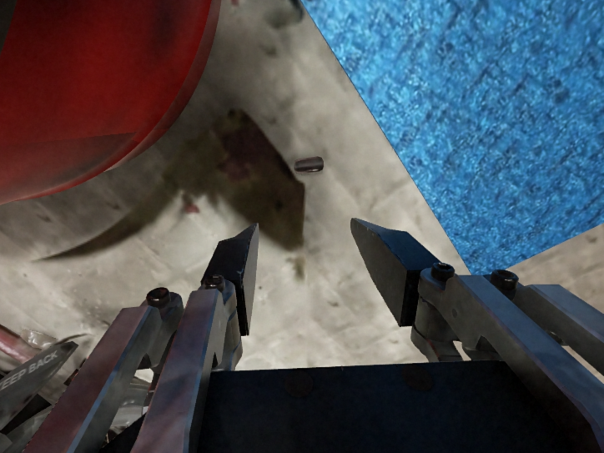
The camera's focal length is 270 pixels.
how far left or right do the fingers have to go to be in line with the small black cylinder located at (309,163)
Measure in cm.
3.1 cm right.
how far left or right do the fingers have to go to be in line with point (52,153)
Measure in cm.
16.9 cm left.
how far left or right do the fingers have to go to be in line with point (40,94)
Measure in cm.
13.3 cm left.
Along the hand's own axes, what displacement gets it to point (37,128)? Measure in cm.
It's 14.9 cm left, 4.6 cm up and 3.7 cm forward in the gripper's frame.
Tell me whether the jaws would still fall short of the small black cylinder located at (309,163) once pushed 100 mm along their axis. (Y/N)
Y.
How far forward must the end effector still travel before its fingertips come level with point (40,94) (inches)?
Close to 1.0 in.
